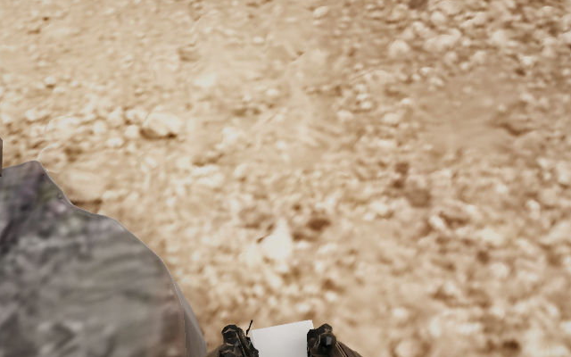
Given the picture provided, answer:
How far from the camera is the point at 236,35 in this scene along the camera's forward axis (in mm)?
174

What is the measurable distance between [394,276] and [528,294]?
28mm

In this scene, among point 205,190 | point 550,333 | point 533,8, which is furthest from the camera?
point 533,8

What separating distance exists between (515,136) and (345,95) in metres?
0.044

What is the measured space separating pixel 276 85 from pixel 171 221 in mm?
49

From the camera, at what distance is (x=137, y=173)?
0.150 metres

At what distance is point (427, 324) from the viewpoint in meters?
0.126

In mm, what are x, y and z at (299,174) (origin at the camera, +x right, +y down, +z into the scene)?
(3, -1, 148)

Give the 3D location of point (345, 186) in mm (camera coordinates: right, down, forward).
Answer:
(14, 2, 143)

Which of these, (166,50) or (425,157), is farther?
(166,50)

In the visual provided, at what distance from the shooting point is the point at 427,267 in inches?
5.26

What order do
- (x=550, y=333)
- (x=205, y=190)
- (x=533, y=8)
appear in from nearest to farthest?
(x=550, y=333) < (x=205, y=190) < (x=533, y=8)

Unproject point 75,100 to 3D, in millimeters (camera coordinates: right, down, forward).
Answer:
(-58, -22, 165)

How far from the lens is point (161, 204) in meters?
0.144

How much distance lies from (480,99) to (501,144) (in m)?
0.014

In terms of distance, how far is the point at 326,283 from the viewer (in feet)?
0.433

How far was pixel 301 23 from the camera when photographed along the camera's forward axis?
17.3 centimetres

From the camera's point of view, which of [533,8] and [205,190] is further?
[533,8]

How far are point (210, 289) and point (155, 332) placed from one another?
31 millimetres

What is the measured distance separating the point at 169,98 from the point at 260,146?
3.2 cm

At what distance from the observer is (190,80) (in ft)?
0.543

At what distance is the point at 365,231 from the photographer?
136mm
